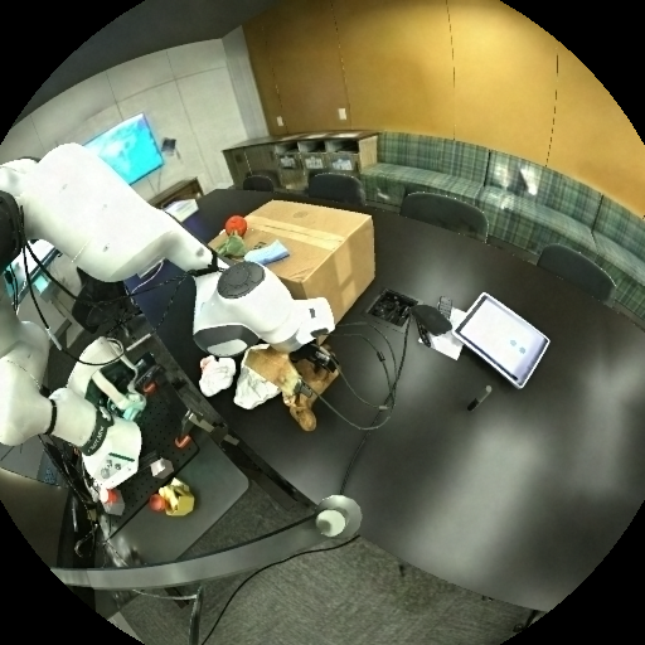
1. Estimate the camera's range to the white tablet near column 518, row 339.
58.9 centimeters
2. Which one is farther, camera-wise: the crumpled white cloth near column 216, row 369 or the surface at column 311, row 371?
the crumpled white cloth near column 216, row 369
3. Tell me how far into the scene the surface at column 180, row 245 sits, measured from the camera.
32.7 centimeters
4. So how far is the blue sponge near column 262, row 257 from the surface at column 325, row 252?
16.4 centimeters
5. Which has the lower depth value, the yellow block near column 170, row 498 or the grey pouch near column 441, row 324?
the yellow block
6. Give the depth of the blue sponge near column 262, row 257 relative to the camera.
63.1 centimeters
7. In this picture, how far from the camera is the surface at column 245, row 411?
67.6 centimeters
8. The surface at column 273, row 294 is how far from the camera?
34.6 centimeters
